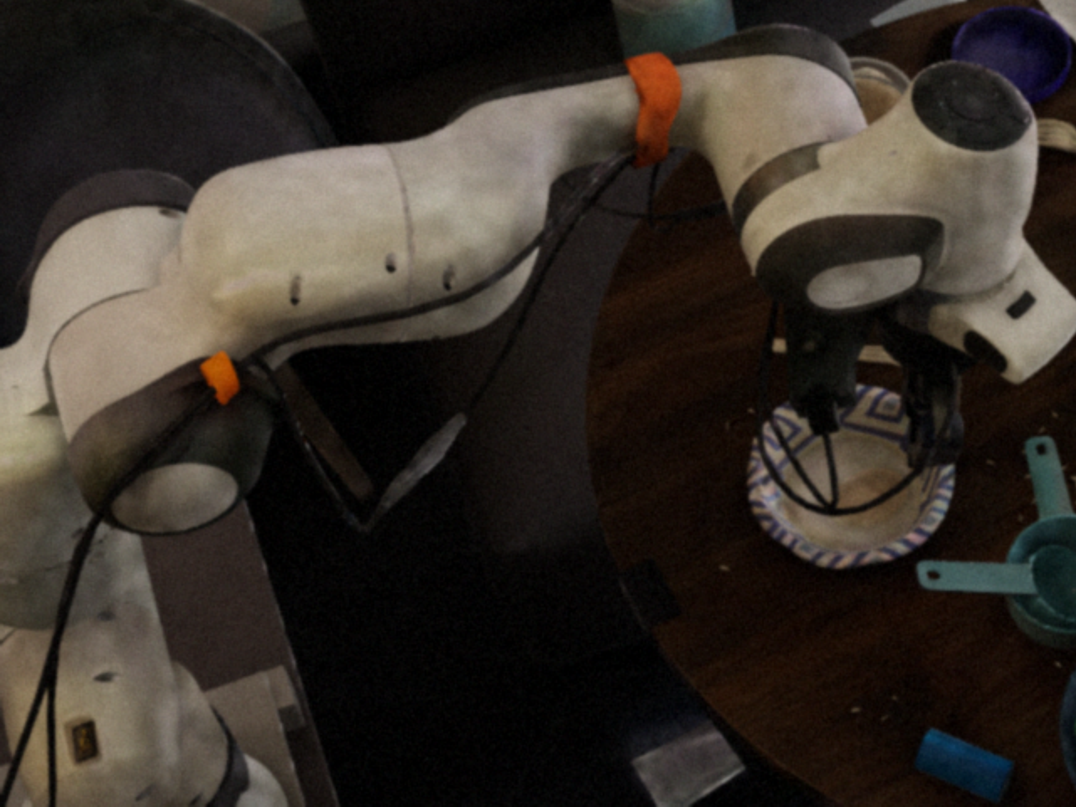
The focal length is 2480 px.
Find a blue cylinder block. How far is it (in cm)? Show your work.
Pixel: (934, 755)
Edge pixels: (919, 747), (1008, 784)
Size in the image = √((1008 − 919)² + (784 − 747)²) = 96 px
Actual size ≈ 6.3 cm
Depth = focal length × actual size ÷ size in the image = 2480 × 6.3 ÷ 96 = 162.8 cm
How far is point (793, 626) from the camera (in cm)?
175.0
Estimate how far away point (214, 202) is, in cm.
131.3
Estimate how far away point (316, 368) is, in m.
3.225
